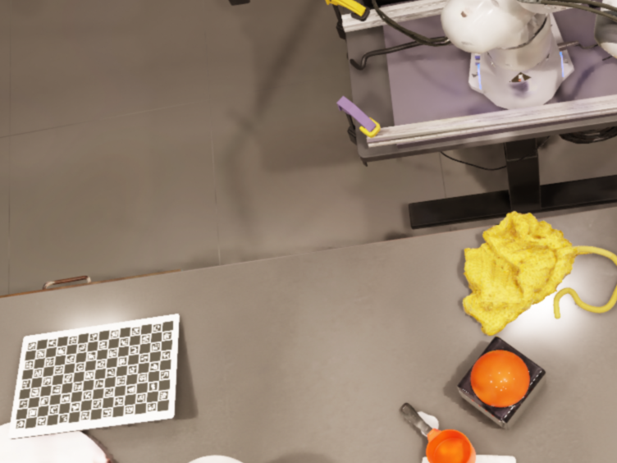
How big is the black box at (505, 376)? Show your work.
True size ≈ 11.3 cm
Opposite edges: (480, 411), (523, 354)
Size in pixels = √((523 - 480)² + (411 - 354)²) = 71 px
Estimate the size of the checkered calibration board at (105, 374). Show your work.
True size ≈ 29.9 cm
Opposite edges: (15, 386), (177, 366)
Size in pixels = √((177 - 15)² + (386 - 366)²) = 163 px
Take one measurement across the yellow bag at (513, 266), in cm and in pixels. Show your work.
True size ≈ 19.9 cm
Opposite edges: (464, 310), (556, 229)
Size in pixels = √((556 - 464)² + (310 - 229)²) = 123 px
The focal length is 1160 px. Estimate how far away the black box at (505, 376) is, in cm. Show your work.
Depth = focal length · true size / size in pixels = 1160 · 11.3 / 71 = 184.6 cm
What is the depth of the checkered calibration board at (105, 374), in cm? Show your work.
Depth = focal length · true size / size in pixels = 1160 · 29.9 / 163 = 212.8 cm
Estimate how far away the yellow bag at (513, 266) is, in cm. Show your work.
Depth = focal length · true size / size in pixels = 1160 · 19.9 / 123 = 187.7 cm
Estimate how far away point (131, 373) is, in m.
2.010
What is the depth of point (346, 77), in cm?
316.7
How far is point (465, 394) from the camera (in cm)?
181.1
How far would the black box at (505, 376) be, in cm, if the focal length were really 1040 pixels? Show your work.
Depth = focal length · true size / size in pixels = 1040 · 11.3 / 71 = 165.5 cm
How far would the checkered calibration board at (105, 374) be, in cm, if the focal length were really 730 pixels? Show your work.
Depth = focal length · true size / size in pixels = 730 · 29.9 / 163 = 133.9 cm
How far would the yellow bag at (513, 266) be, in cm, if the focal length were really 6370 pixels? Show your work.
Depth = focal length · true size / size in pixels = 6370 · 19.9 / 123 = 1030.6 cm
